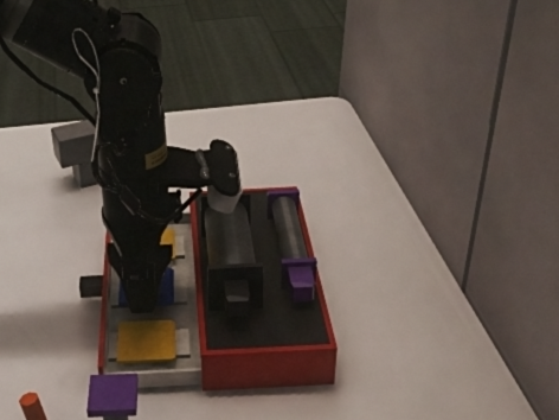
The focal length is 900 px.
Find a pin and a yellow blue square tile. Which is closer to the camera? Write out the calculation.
Pin: pixel (27, 400), depth ≈ 65.1 cm
Yellow blue square tile: pixel (141, 345), depth ≈ 76.9 cm
Depths: 65.1 < 76.9
Closer: pin
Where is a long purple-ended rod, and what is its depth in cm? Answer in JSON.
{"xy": [117, 402], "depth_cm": 54.9}
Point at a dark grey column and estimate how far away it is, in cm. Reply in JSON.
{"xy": [236, 252], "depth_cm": 75.9}
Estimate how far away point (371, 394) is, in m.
0.734
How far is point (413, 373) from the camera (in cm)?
75.1
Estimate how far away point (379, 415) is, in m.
0.715
